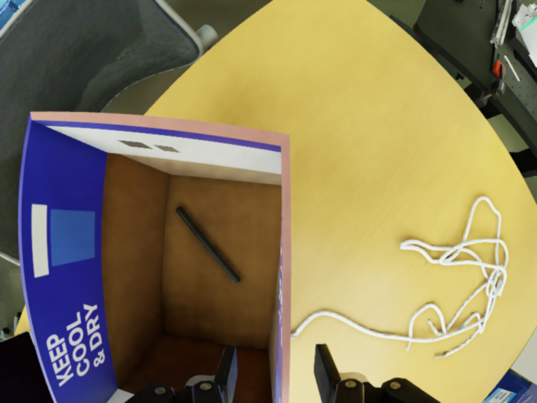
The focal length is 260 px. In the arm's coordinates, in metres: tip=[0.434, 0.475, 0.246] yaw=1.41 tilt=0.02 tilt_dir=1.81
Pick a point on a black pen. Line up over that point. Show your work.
Black pen: at (224, 264)
Where the gripper would land: (268, 274)
Error right in the image ≈ -0.055 m
Error up in the image ≈ 0.014 m
Image right, in the arm's axes = (cos(yaw), sin(yaw)) = (cos(1.41), sin(1.41)) = (0.160, 0.987)
Image up, in the arm's axes = (-sin(yaw), cos(yaw)) = (-0.987, 0.160)
Move = error right × image right + error up × image up = -0.055 × (0.160, 0.987) + 0.014 × (-0.987, 0.160) = (-0.023, -0.052) m
Target = tip + move = (0.434, 0.475) + (-0.023, -0.052) = (0.411, 0.423) m
Distance to move = √((-0.023)² + (-0.052)²) = 0.057 m
Lined up before the move (within 0.02 m)? 0.057 ≥ 0.02, so no
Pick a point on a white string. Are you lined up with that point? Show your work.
White string: at (394, 336)
Where the gripper would land: (268, 274)
Error right in the image ≈ 0.190 m
Error up in the image ≈ -0.111 m
Image right, in the arm's axes = (cos(yaw), sin(yaw)) = (cos(1.41), sin(1.41)) = (0.160, 0.987)
Image up, in the arm's axes = (-sin(yaw), cos(yaw)) = (-0.987, 0.160)
Move = error right × image right + error up × image up = 0.190 × (0.160, 0.987) + (-0.111) × (-0.987, 0.160) = (0.140, 0.170) m
Target = tip + move = (0.434, 0.475) + (0.140, 0.170) = (0.574, 0.645) m
Distance to move = √(0.140² + 0.170²) = 0.220 m
Lined up (within 0.02 m)? 0.220 ≥ 0.02, so no
